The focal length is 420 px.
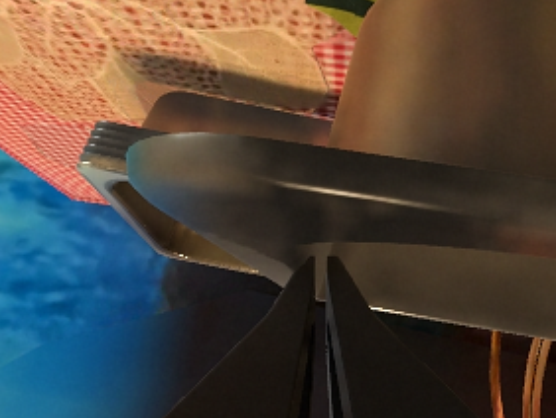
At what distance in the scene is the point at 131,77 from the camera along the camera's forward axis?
0.371m

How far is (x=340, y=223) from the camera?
0.043m

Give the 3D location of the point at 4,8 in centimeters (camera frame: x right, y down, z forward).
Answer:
(-19.8, -14.9, 32.3)

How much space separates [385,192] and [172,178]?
1.9 centimetres

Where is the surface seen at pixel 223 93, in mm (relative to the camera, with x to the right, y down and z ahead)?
(-44, -100, 360)

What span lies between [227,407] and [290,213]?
1.16 inches

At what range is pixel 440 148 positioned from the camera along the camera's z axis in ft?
0.175

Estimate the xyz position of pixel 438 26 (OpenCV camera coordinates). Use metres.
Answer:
(0.025, -0.029, 0.061)

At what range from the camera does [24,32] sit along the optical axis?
0.345m

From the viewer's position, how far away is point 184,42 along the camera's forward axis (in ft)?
1.017

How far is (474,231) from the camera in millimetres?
36

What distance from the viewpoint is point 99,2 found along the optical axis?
0.961ft

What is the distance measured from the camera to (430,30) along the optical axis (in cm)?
6.2

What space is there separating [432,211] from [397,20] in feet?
0.165

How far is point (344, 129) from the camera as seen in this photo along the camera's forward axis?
7.1 centimetres

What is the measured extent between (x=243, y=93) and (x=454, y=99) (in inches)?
12.38
